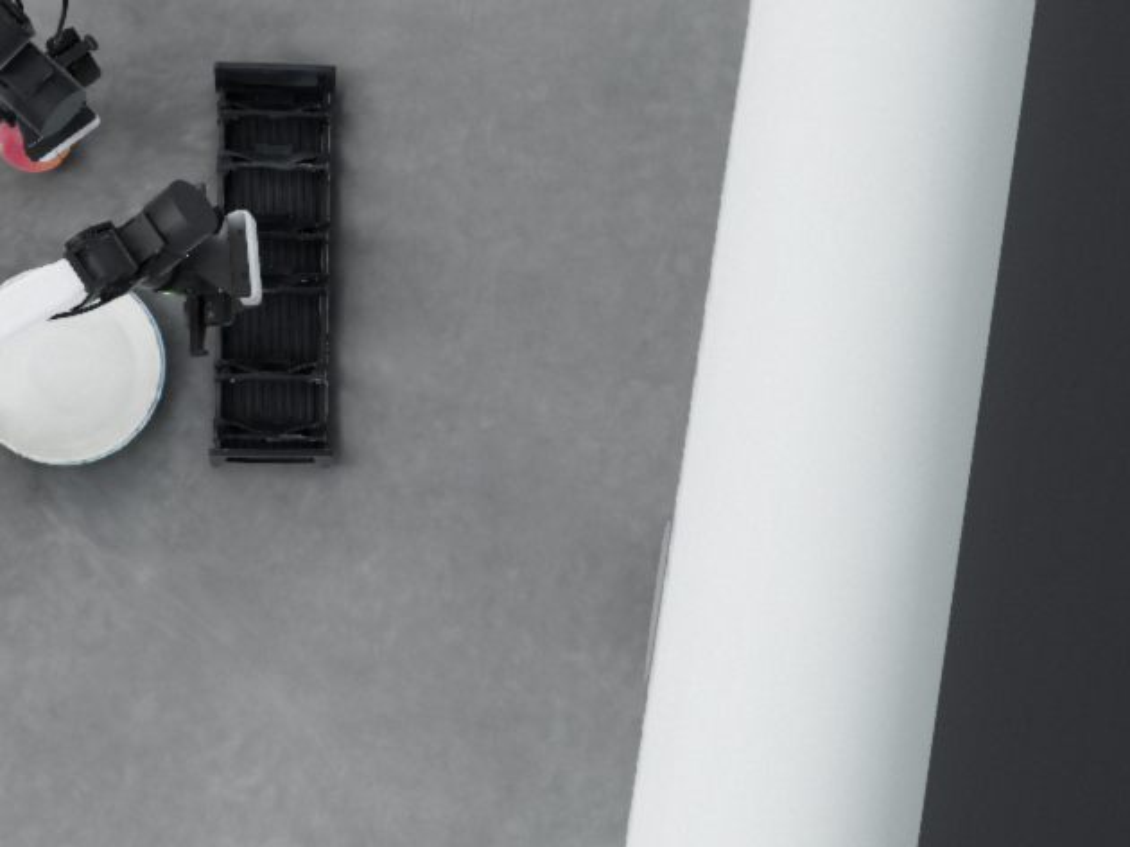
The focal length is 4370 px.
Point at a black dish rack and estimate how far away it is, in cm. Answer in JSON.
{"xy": [278, 404], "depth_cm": 439.8}
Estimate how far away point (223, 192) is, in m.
4.408
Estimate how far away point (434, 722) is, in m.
4.383
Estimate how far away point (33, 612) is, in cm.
435.9
